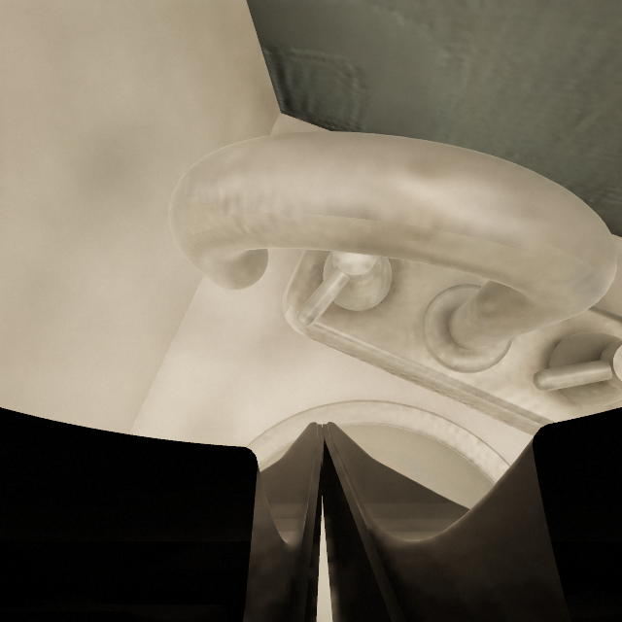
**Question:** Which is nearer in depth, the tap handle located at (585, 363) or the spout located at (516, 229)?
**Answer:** the spout

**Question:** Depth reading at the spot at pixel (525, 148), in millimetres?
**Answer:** 199 millimeters

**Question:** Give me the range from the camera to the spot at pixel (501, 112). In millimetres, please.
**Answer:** 184 millimeters

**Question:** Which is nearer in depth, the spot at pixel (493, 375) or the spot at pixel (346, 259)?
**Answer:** the spot at pixel (346, 259)

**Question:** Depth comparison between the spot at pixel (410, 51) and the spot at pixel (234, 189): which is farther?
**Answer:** the spot at pixel (410, 51)

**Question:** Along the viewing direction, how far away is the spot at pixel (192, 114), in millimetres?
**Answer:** 182 millimeters

